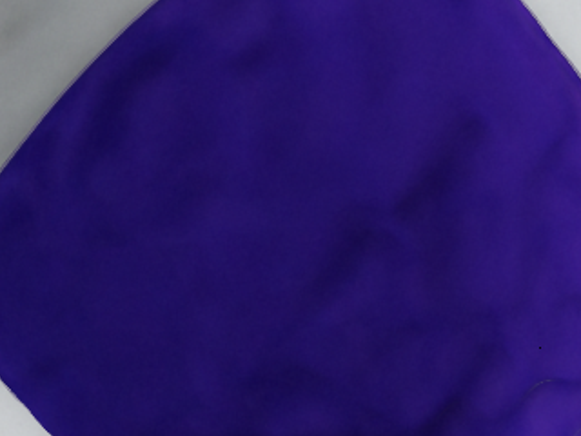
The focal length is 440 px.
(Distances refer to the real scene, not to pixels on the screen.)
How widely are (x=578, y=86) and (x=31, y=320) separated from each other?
218 millimetres

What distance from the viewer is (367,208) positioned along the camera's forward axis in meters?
0.133

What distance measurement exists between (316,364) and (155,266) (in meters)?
0.060

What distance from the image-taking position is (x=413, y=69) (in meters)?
0.132

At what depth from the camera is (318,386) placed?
13.6 cm

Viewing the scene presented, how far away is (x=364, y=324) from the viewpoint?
0.441 ft

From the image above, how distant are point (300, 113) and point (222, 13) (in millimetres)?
42

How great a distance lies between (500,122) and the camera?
0.134 metres

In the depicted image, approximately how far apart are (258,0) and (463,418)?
161 mm

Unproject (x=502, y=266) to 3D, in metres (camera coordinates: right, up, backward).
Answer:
(0.070, -0.015, -0.134)

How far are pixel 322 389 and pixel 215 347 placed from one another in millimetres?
38

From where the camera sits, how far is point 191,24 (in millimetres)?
129

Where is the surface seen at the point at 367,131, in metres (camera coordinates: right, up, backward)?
(0.023, 0.026, -0.130)

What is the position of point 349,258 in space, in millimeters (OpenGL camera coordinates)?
(18, -13, -136)

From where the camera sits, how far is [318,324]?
133 mm

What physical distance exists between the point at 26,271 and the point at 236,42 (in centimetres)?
10.5

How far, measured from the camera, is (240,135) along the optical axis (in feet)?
0.429

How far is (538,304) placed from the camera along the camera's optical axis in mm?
136
